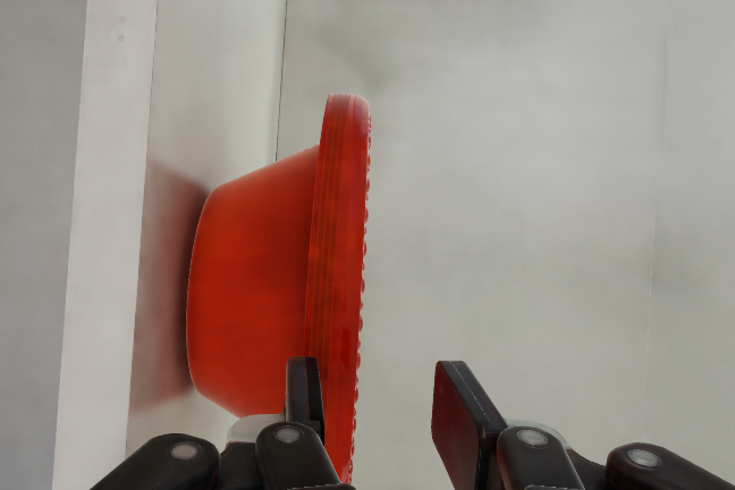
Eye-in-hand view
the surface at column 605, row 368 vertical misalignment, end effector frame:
0.105 m down
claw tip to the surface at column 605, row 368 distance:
0.338 m
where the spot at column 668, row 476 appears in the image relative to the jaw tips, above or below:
below
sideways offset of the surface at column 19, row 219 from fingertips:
0.208 m to the left
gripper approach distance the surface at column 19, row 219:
0.330 m
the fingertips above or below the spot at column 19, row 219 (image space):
below
